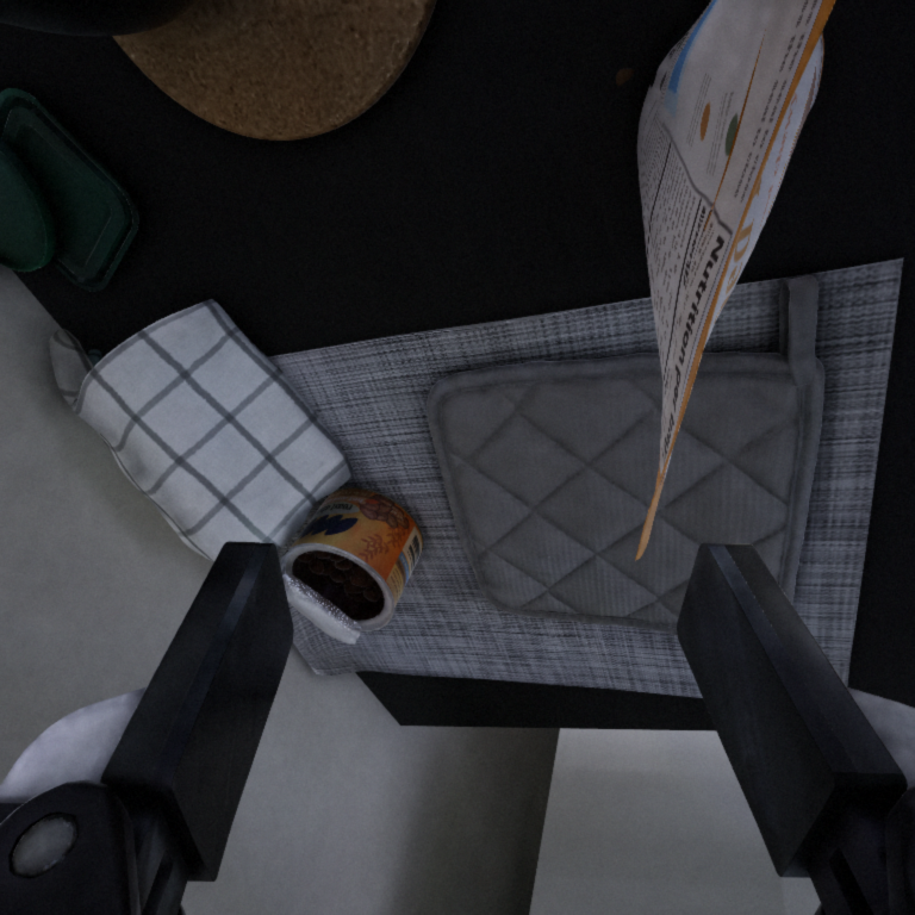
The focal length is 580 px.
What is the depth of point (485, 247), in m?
0.293
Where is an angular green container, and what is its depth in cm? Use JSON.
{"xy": [95, 194], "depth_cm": 33.5}
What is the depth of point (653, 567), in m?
0.372
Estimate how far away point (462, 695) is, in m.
0.559
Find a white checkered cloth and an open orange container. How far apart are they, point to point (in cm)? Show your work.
White checkered cloth: at (210, 483), depth ≈ 36.8 cm
Open orange container: at (383, 547), depth ≈ 39.1 cm
Offset across the image ≈ 11.5 cm
Depth offset = 39.1 - 36.8 = 2.3 cm
Straight-line distance = √(offset across the image² + depth offset²) = √(11.5² + 2.3²) = 11.7 cm
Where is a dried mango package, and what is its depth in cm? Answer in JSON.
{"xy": [716, 138], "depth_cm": 12.6}
